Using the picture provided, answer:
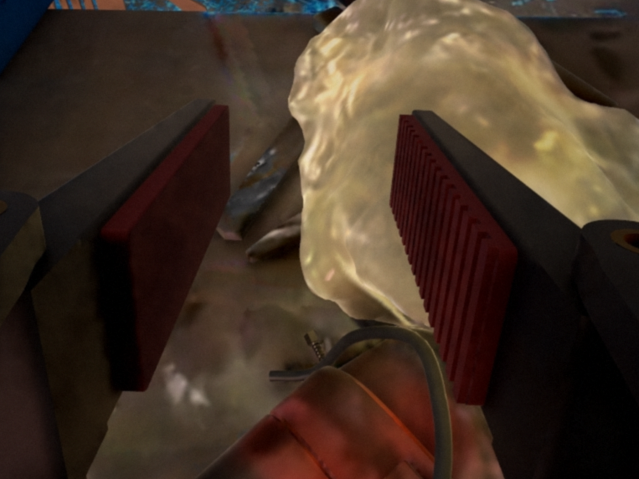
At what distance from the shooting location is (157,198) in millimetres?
65

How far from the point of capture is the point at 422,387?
185 mm

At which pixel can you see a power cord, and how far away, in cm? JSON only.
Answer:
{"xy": [441, 425], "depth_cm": 16.0}

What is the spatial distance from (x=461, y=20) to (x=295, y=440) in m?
0.170

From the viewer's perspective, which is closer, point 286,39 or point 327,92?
point 327,92

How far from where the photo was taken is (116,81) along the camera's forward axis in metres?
0.370

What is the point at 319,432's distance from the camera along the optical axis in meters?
0.169

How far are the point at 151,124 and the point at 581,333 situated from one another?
0.342 m

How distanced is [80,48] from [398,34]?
0.874ft

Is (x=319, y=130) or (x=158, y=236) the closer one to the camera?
(x=158, y=236)

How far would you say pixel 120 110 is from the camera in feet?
1.163

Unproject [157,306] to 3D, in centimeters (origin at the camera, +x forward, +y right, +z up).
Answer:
(6.8, -2.0, -0.8)

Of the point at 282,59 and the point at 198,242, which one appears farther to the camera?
the point at 282,59

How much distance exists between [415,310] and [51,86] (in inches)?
12.86

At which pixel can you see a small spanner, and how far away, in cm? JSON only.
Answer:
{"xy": [280, 237], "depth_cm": 29.7}

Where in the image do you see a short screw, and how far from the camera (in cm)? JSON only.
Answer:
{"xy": [312, 339], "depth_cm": 26.3}

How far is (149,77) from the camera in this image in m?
0.374

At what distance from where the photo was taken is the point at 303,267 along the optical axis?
20.9 centimetres

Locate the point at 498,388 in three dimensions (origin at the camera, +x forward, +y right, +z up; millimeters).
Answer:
(60, 20, -17)

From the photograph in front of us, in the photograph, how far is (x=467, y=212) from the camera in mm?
66
